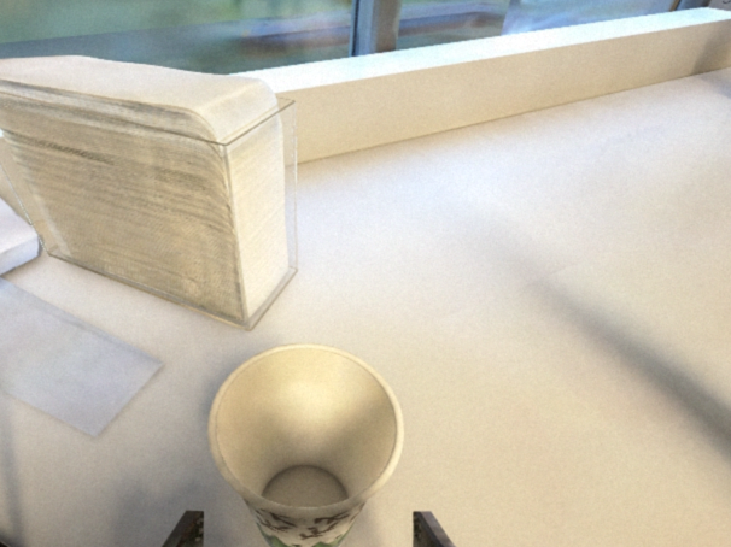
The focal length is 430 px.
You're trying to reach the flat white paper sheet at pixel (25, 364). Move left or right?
Left.
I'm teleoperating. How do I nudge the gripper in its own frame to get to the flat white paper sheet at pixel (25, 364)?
23.5 cm left; 5.0 cm up; 17.1 cm forward.
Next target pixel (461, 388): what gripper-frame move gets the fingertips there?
12.4 cm right; 3.2 cm up; 15.8 cm forward.
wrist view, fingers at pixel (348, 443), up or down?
Up.
